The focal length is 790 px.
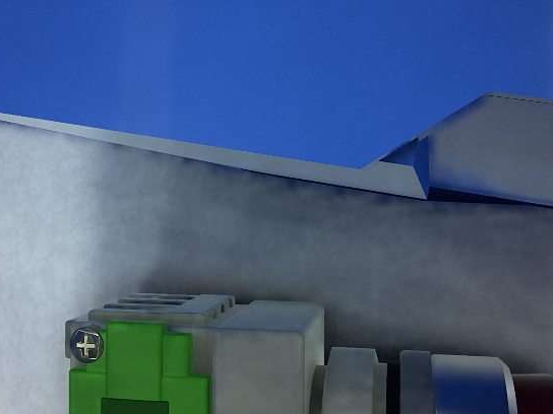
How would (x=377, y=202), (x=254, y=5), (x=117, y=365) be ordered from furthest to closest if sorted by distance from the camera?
(x=377, y=202)
(x=117, y=365)
(x=254, y=5)

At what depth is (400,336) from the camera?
0.132 m

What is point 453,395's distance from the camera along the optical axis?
0.108m

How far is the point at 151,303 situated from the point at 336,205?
3.5cm

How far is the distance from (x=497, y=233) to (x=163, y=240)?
0.057m

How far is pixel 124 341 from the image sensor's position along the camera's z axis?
0.357 feet

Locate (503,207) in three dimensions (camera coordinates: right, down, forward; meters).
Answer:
(0.036, 0.000, 0.129)

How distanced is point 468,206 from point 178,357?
54 millimetres

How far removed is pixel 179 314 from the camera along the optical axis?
11.2cm

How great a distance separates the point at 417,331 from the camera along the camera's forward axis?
0.131m

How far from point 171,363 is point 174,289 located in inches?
1.25

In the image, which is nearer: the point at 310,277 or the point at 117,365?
the point at 117,365

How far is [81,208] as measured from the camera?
0.467ft

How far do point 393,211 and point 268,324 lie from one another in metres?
0.033

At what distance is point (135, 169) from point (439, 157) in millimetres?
88

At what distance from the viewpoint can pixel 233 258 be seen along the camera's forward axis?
0.137 metres

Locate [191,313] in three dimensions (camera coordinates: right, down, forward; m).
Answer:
(-0.012, 0.015, 0.112)

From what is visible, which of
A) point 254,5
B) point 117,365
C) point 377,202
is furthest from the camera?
point 377,202

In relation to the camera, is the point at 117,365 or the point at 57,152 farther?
the point at 57,152

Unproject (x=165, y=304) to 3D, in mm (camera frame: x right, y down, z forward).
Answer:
(-17, 15, 121)

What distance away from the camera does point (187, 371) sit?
0.108m

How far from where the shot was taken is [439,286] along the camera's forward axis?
130 millimetres

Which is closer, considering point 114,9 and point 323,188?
point 114,9
